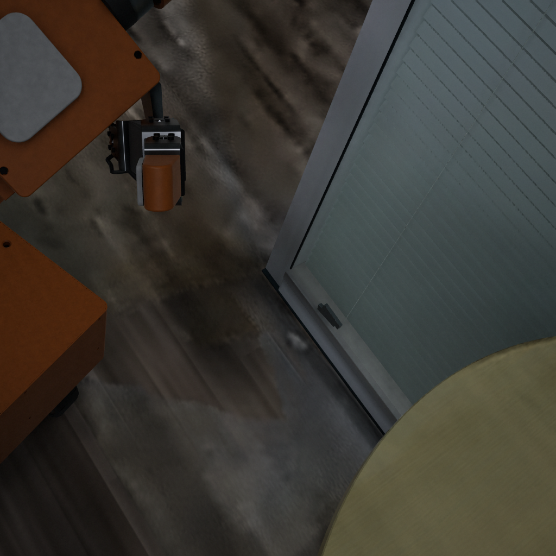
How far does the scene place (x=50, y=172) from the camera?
0.500 m

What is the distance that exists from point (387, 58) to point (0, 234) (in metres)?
0.559

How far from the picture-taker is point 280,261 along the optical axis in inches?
55.40

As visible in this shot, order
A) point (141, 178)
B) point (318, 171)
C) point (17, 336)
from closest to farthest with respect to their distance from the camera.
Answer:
1. point (141, 178)
2. point (17, 336)
3. point (318, 171)

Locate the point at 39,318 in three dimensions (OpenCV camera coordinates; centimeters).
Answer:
(-30.7, 5.2, 99.7)

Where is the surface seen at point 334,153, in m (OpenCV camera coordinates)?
(0.082, -0.182, 1.128)

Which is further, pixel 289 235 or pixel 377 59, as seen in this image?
pixel 289 235

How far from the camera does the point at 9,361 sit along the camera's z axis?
0.960m

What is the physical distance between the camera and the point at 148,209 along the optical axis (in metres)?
0.412

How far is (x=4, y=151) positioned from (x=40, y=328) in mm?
540

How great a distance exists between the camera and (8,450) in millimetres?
1039

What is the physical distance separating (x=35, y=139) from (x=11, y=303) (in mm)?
553

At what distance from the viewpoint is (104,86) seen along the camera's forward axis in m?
0.505

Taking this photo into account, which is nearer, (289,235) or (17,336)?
(17,336)

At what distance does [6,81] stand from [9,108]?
1.7 centimetres

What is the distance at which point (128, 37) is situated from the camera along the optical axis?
1.661 ft

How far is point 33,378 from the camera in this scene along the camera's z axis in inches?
37.66

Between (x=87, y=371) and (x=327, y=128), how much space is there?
0.497 m

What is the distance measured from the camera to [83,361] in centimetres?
108.1

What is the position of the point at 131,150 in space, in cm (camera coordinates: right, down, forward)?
(-9.8, -8.5, 51.3)

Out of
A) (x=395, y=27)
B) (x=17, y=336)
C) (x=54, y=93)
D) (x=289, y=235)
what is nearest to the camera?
(x=54, y=93)

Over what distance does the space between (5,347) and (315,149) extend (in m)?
0.525

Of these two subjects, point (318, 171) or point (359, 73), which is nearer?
point (359, 73)
